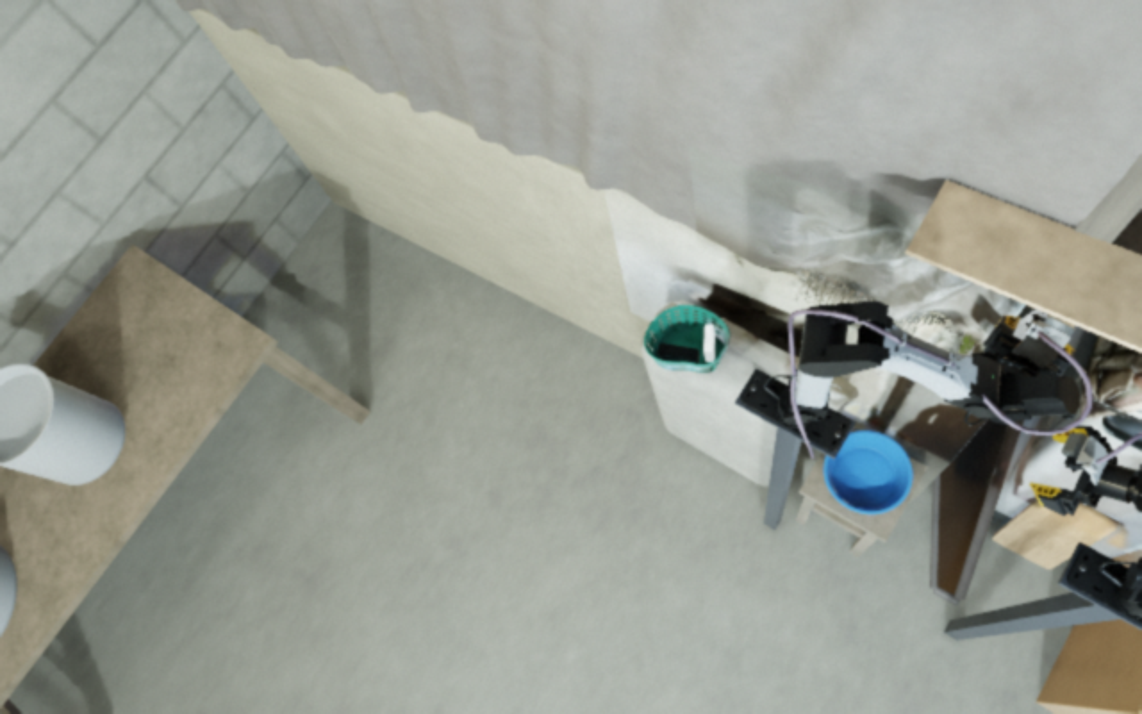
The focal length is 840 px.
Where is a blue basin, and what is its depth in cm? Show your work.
Position in the image: (860, 488)
Opposite edges: (839, 503), (898, 444)
Span in pixels = √((898 - 839)² + (503 - 444)²) = 83 px
Physical span ≈ 22.0 cm
Depth = focal length × physical span / span in pixels = 840 × 22.0 / 83 = 222.7 cm
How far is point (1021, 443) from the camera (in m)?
2.374
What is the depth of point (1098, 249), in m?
1.223
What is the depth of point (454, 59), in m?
1.752
